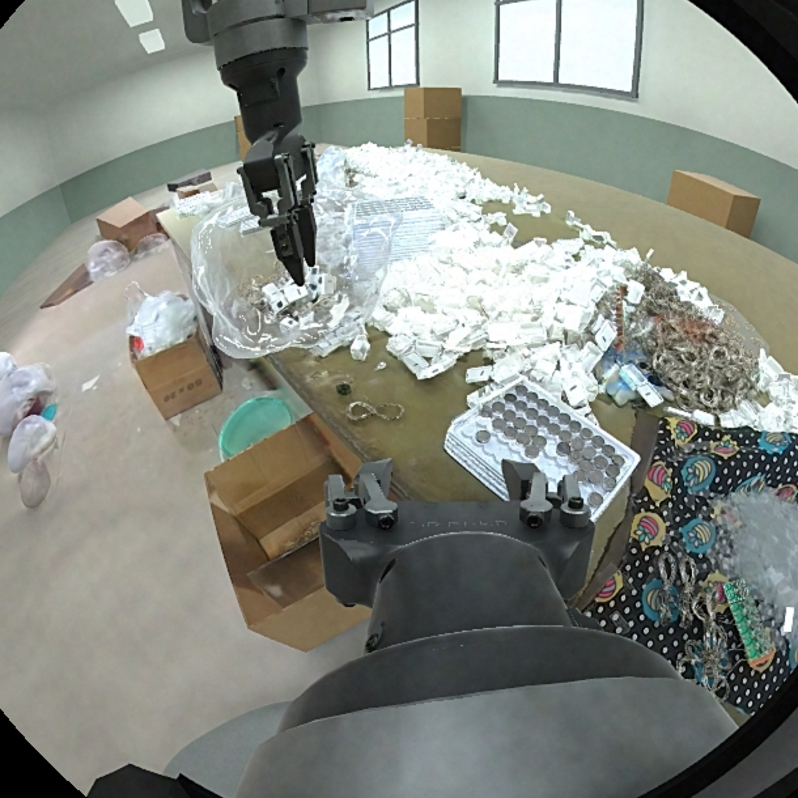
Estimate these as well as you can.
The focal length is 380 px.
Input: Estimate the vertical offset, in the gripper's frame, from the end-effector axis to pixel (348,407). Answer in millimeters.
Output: up by 18 millimeters
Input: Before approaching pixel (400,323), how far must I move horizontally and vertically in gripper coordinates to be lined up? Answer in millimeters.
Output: left by 42 millimeters, up by 99 millimeters
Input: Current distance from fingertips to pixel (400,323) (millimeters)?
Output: about 219 millimeters
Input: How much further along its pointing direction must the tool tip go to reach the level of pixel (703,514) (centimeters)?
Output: about 0.6 centimeters
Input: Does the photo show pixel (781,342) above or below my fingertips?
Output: above
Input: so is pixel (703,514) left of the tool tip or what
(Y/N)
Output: N
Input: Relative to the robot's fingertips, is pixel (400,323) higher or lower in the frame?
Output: higher
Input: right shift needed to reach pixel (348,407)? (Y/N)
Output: N
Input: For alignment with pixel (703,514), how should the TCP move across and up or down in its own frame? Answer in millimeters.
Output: right by 212 millimeters, down by 62 millimeters
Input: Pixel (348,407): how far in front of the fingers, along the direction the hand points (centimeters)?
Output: about 10.7 centimeters
